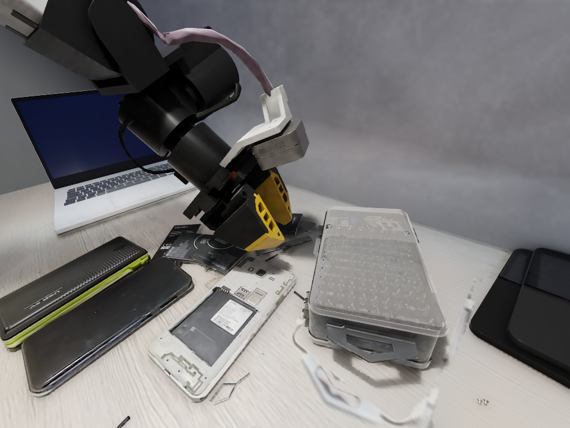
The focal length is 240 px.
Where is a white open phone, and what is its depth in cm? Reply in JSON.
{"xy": [245, 308], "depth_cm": 24.5}
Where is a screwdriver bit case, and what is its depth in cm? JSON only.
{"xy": [367, 292], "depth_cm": 18.3}
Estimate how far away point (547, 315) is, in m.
0.195
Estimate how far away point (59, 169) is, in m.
0.603
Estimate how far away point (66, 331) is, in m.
0.233
